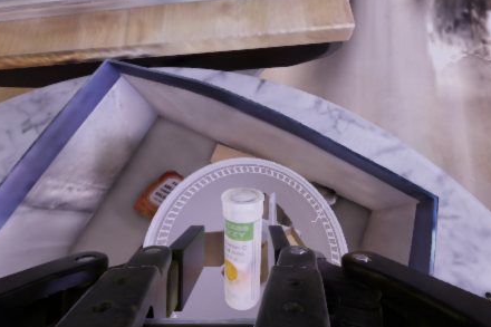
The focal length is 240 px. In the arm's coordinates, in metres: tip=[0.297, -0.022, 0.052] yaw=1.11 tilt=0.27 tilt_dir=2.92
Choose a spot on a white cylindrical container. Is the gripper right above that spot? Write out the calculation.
White cylindrical container: pixel (242, 241)
Spot straight below the gripper: (246, 240)
Gap right in the picture: about -0.003 m
Gap up in the picture: about -0.001 m
Picture right, in the arm's axes = (cos(yaw), sin(yaw)) = (cos(1.11), sin(1.11)) = (0.445, 0.896)
Picture up, in the arm's axes = (-sin(yaw), cos(yaw)) = (-0.896, 0.445)
Move = gap right * picture right + gap up * picture up = -0.003 * (0.445, 0.896) + (-0.001) * (-0.896, 0.445) = (0.000, -0.003) m
Target = tip + move = (0.297, -0.022) + (0.000, -0.003) = (0.297, -0.025) m
Length of the move = sqrt(0.000^2 + (-0.003)^2) = 0.003 m
Lined up (within 0.02 m)? 0.003 < 0.02, so yes
